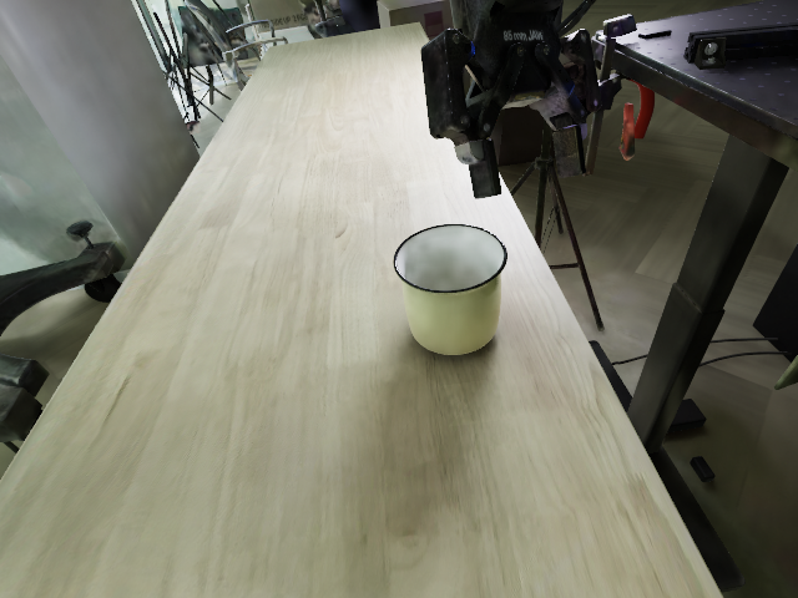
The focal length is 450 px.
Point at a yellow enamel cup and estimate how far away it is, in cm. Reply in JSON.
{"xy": [461, 313], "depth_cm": 36.5}
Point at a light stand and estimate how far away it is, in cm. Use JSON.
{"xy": [544, 163], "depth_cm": 122.2}
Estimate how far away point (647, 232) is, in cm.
162.3
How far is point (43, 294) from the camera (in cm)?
147.8
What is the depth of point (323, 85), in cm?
109.5
